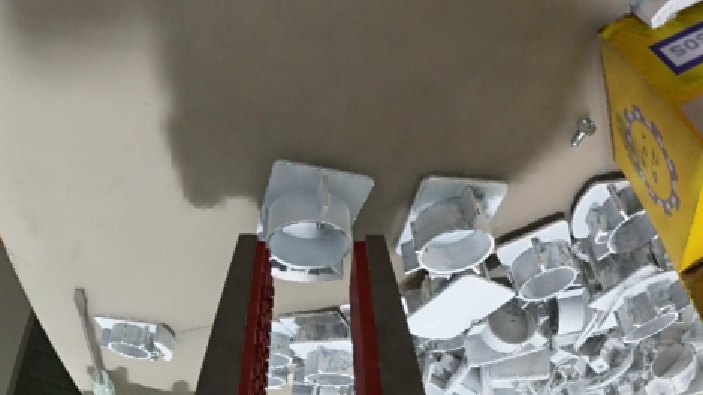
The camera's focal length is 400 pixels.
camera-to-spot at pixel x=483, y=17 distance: 8 centimetres
